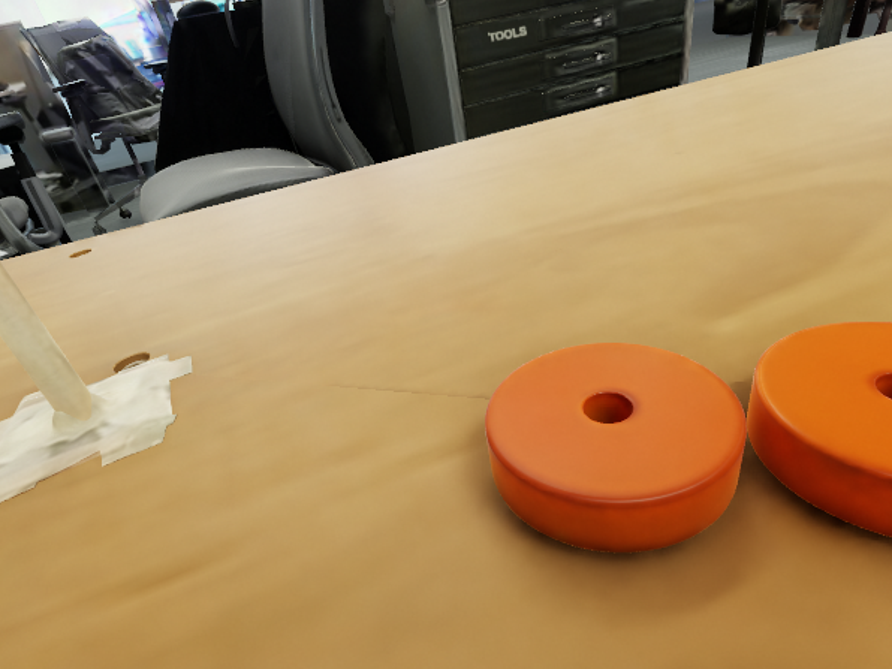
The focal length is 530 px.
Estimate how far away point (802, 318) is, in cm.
10.8
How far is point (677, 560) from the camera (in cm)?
6.9
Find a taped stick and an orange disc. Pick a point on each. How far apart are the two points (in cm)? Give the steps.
Taped stick: pixel (98, 418), depth ~ 11.5 cm
Orange disc: pixel (560, 449), depth ~ 7.3 cm
Difference in the image plane ~ 9.1 cm
Depth difference = 11.5 - 7.3 = 4.2 cm
Total distance = sqrt(difference in the image plane**2 + depth difference**2) = sqrt(9.1**2 + 4.2**2) = 10.0 cm
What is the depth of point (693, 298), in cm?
12.1
